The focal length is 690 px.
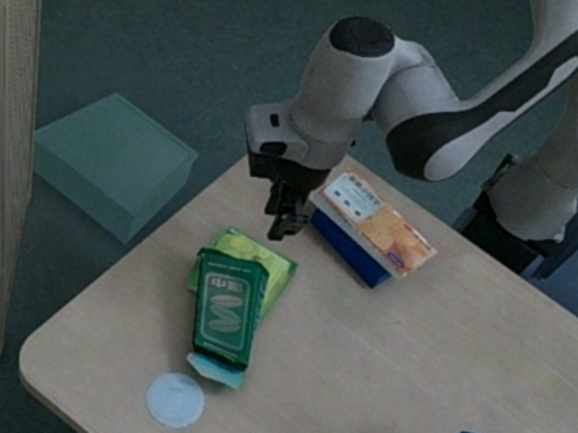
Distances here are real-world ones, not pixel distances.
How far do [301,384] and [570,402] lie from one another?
1.522 ft

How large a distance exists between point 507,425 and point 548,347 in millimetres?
193

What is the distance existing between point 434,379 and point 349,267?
224 mm

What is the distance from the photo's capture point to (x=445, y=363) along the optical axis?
108.2 centimetres

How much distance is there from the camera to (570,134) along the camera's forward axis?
1168 mm

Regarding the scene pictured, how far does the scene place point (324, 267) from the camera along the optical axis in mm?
1126

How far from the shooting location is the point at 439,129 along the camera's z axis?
0.737 m

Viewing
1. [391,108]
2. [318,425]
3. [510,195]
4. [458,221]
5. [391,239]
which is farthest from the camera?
[458,221]

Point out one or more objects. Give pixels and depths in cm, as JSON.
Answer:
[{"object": "plain blue box", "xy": [320, 220], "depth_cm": 115.4}, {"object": "dark green package", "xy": [221, 358], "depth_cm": 92.2}, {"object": "orange biscuit package", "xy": [369, 212], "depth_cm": 114.0}]

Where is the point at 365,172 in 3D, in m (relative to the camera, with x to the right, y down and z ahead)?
(0.144, -0.084, 1.301)

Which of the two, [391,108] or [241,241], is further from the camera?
[241,241]

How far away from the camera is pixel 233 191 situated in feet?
3.824

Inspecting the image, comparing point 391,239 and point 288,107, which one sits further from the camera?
point 391,239

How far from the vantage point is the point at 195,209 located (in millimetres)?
1115

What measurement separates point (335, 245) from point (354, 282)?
73mm

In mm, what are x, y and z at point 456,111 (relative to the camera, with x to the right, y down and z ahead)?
(182, -115, 747)

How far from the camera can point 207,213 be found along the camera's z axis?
111.8 centimetres

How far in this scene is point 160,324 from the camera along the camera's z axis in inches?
38.10
